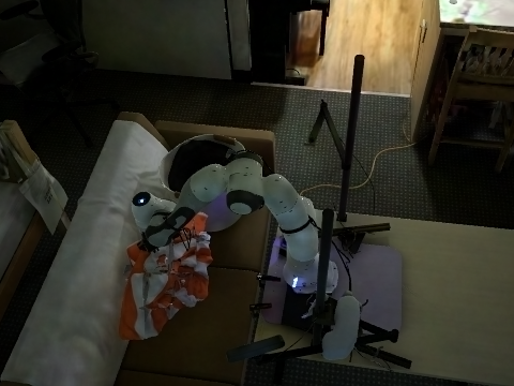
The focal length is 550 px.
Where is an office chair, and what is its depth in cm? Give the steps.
Position in the image: (24, 64)
Edges: (18, 88), (99, 59)
Span in pixels = sqrt((99 - 18)^2 + (88 - 59)^2) = 86 px
Actual span ≈ 52.3 cm
Distance = focal length * actual span / span in pixels = 550 * 52.3 / 86 = 334.5 cm
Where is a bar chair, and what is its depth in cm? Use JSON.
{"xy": [464, 72], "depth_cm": 302.0}
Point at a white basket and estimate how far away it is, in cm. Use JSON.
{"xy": [232, 145], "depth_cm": 272.1}
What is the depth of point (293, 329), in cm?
216.3
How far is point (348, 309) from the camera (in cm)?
176.5
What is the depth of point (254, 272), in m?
2.666
